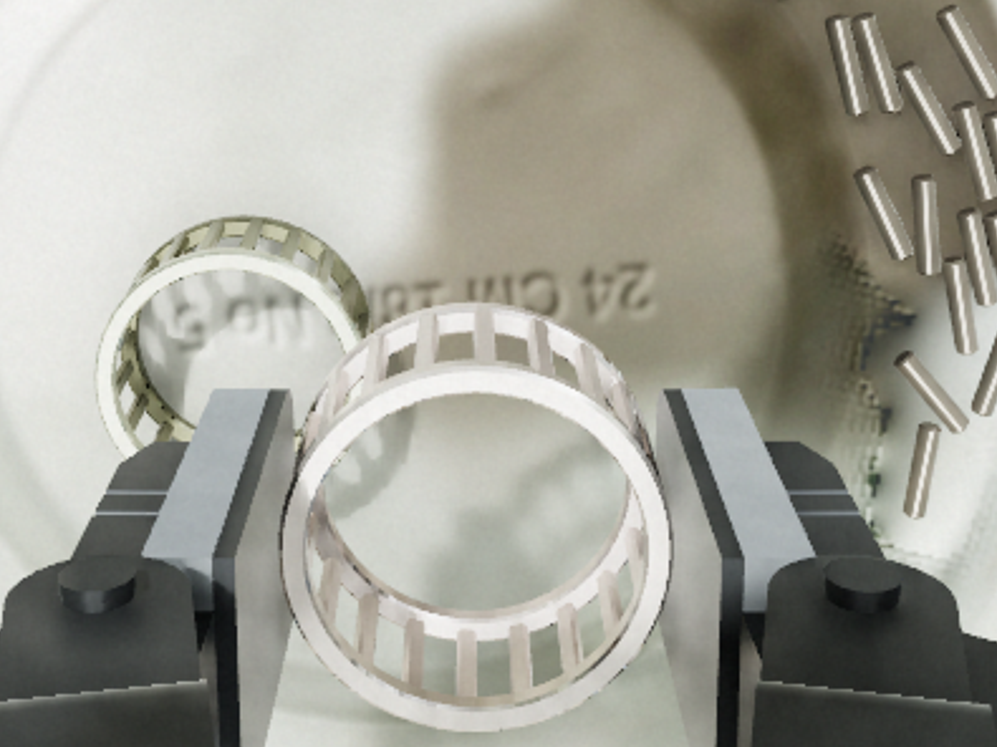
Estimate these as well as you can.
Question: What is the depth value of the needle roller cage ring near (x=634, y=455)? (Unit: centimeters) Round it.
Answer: 14 cm.

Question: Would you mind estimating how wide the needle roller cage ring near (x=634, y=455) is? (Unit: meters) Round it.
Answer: 0.03 m.

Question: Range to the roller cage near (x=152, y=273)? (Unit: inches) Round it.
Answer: 8 in.

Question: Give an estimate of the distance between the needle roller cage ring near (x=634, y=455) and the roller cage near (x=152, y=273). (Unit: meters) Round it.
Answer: 0.08 m.

